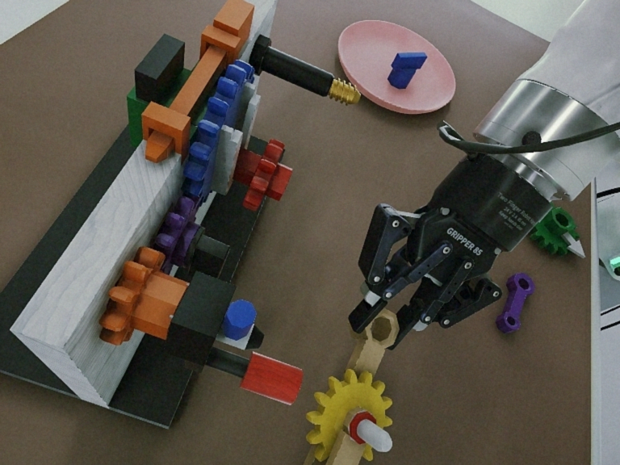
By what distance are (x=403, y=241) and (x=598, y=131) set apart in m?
0.35

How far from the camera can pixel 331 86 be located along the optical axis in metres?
0.36

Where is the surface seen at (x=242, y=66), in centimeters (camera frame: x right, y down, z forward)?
(-4.5, -11.1, 28.4)

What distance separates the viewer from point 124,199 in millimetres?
233

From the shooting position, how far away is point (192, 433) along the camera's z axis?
361mm

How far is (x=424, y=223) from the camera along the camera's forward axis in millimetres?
322

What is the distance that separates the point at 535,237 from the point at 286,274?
0.36 metres

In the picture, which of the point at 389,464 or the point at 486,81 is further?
the point at 486,81

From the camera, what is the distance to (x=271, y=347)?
415 mm

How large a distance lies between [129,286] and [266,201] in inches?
11.12

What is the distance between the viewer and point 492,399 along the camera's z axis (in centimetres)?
45.5

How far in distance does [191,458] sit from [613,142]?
1.291ft

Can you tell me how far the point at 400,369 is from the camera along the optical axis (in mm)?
442

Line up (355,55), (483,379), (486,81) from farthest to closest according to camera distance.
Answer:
(486,81) > (355,55) > (483,379)

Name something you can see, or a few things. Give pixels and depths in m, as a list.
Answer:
- crank (256, 374): 0.270 m
- blue gear wheel (214, 130): 0.255 m
- pinion (135, 307): 0.228 m
- blue octagonal cylinder (246, 316): 0.224 m
- blue t-shaped knob (405, 60): 0.627 m
- yellow gear (351, 388): 0.332 m

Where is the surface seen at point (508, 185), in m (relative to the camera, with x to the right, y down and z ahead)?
(0.138, -0.033, 0.296)

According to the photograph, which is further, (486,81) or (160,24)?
(486,81)

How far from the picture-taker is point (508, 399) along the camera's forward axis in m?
0.46
